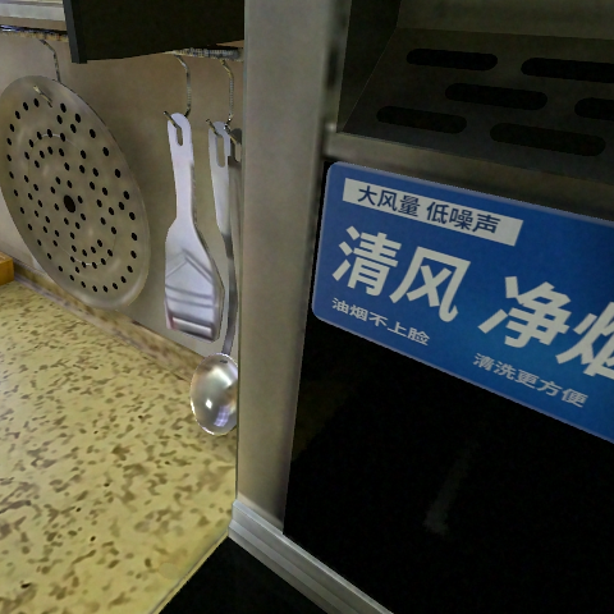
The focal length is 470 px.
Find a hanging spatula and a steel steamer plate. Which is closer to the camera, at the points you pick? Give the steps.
Hanging spatula: pixel (196, 310), depth ~ 41.3 cm
Steel steamer plate: pixel (92, 251), depth ~ 48.6 cm
Depths: 41.3 < 48.6
Closer: hanging spatula
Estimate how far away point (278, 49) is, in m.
0.178
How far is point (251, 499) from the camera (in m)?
0.324
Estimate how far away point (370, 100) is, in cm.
18.0
